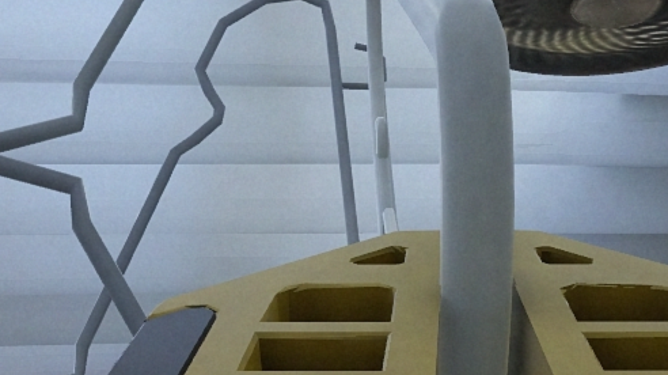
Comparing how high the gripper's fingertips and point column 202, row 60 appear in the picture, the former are lower.
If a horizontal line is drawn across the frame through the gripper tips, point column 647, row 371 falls below it.
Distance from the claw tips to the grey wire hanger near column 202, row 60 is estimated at 0.446 m.
